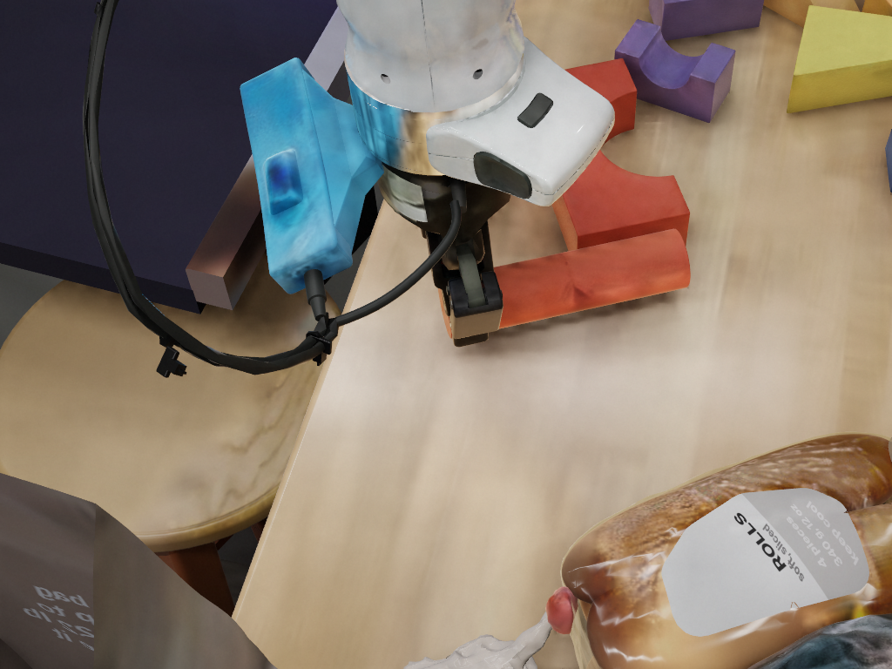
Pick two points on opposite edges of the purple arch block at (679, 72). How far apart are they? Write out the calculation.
Physical span ≈ 8.6 cm
Edge pixels: (615, 51), (729, 89)
Apparent span = sqrt((729 - 615)^2 + (89 - 51)^2) = 120 px
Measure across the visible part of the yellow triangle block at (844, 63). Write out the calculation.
Physical span ≈ 6.8 cm
Edge pixels: (839, 104), (851, 10)
Apparent span = sqrt((851 - 839)^2 + (104 - 10)^2) = 95 px
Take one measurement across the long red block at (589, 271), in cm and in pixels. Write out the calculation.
Physical span ≈ 3.7 cm
Edge pixels: (584, 248), (597, 307)
Apparent span = sqrt((597 - 584)^2 + (307 - 248)^2) = 60 px
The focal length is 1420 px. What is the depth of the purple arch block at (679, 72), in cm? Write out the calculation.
Distance from the camera = focal length * physical span / apparent span = 1420 * 8.6 / 120 = 101.8 cm
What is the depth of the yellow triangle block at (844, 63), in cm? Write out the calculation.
Distance from the camera = focal length * physical span / apparent span = 1420 * 6.8 / 95 = 101.6 cm
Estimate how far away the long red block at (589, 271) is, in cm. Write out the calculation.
Distance from the camera = focal length * physical span / apparent span = 1420 * 3.7 / 60 = 87.6 cm
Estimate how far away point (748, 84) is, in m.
1.02
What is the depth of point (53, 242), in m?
1.12
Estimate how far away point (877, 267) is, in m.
0.91
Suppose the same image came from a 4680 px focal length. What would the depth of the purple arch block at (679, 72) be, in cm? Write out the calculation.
Distance from the camera = focal length * physical span / apparent span = 4680 * 8.6 / 120 = 335.4 cm
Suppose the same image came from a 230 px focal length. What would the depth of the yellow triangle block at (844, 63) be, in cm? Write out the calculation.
Distance from the camera = focal length * physical span / apparent span = 230 * 6.8 / 95 = 16.5 cm
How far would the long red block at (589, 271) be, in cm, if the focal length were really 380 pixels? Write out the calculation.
Distance from the camera = focal length * physical span / apparent span = 380 * 3.7 / 60 = 23.4 cm
